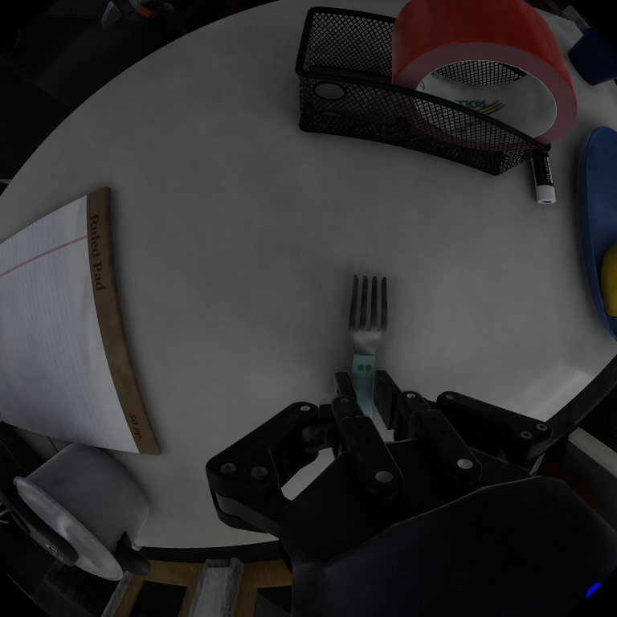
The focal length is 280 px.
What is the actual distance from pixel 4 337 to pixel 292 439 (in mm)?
332

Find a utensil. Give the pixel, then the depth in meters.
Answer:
(361, 383), 0.160 meters

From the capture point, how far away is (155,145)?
15.5 centimetres

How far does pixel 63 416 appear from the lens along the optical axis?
7.14 inches

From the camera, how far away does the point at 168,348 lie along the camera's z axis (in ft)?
0.577

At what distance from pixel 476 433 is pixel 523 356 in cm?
13.1

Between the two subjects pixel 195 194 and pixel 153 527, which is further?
pixel 153 527

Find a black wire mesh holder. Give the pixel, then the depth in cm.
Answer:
(512, 130), 9.7 cm

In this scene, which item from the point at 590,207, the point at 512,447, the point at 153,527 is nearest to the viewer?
the point at 512,447

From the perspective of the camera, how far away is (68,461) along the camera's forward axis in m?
0.154

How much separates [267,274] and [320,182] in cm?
6.7

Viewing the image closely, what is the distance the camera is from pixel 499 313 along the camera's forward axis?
173mm

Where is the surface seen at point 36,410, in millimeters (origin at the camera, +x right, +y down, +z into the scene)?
(-296, 110, 182)

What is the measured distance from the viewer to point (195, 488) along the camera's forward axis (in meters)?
0.195

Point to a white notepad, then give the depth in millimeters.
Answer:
[75,369], 173 millimeters

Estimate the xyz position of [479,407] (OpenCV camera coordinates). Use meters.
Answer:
(0.075, 0.044, 0.101)

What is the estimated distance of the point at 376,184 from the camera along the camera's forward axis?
0.161m

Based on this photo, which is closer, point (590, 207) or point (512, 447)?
point (512, 447)

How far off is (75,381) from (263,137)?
0.246 meters

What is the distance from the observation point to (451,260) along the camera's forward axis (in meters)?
0.168
